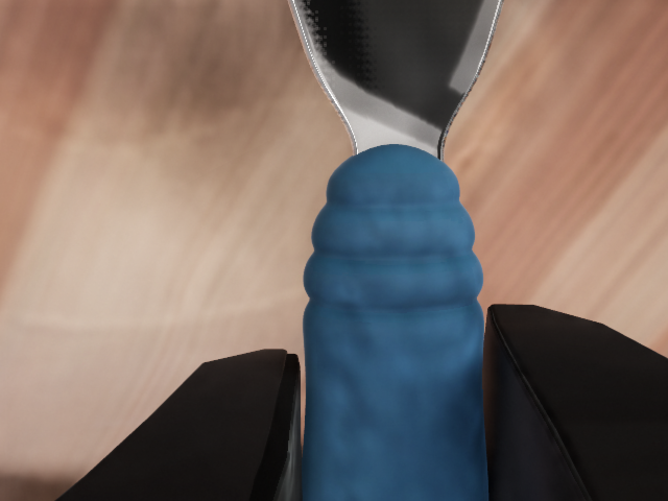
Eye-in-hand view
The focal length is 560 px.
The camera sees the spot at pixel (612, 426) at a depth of 4.5 centimetres.
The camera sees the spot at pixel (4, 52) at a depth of 9.0 centimetres.
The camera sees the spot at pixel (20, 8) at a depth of 8.8 centimetres.
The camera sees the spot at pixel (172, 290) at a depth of 10.8 centimetres.
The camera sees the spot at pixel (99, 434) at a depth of 12.1 centimetres.
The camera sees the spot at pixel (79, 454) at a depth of 12.3 centimetres.
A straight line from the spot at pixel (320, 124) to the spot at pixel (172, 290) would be 4.3 centimetres long.
